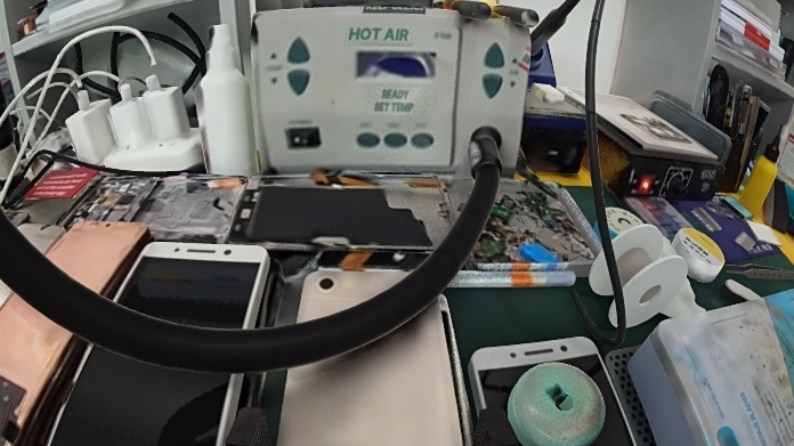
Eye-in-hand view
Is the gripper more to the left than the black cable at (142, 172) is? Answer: No
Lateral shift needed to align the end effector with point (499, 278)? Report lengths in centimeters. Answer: right by 7.1
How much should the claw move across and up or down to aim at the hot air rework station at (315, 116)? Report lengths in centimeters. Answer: left by 3.9, up by 11.4
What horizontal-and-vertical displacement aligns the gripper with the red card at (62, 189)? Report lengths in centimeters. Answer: left by 28.9, up by 7.0
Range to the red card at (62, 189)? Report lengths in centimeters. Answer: 24.8
